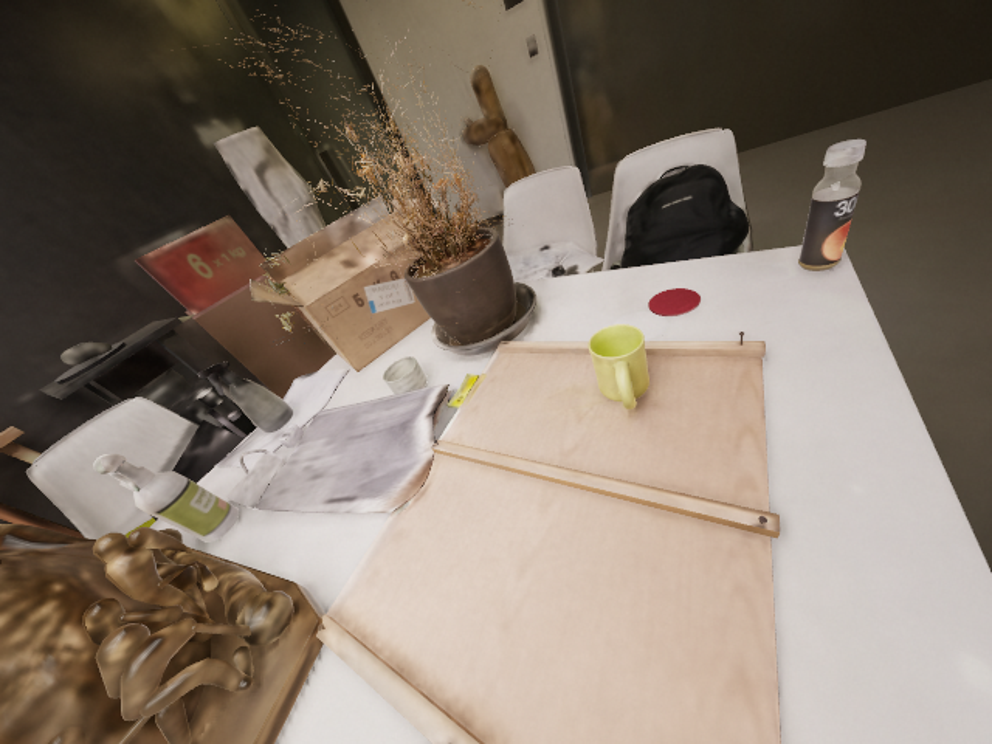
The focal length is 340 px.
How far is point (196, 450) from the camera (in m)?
1.245
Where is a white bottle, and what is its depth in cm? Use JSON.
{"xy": [180, 495], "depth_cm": 58.0}
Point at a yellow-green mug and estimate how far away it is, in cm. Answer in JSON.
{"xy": [626, 346], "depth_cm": 53.5}
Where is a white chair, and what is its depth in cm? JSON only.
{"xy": [554, 203], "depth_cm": 154.8}
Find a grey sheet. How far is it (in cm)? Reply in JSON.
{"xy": [363, 439], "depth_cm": 67.7}
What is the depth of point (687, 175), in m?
1.129
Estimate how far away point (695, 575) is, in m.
0.337
